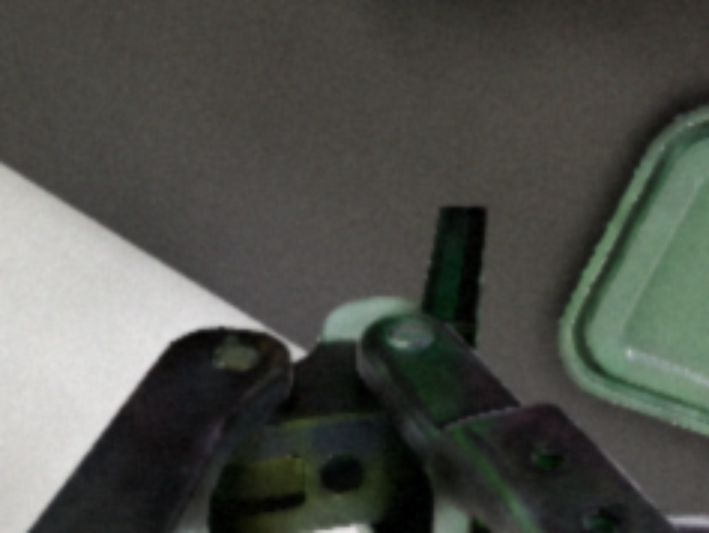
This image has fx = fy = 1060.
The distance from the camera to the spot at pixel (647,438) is 30 cm.
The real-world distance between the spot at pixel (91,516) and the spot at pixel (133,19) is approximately 19 cm.
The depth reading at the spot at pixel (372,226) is 28 cm.
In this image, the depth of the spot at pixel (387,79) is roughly 26 cm.
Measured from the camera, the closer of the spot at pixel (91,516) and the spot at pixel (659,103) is the spot at pixel (91,516).
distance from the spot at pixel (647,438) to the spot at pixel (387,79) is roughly 13 cm
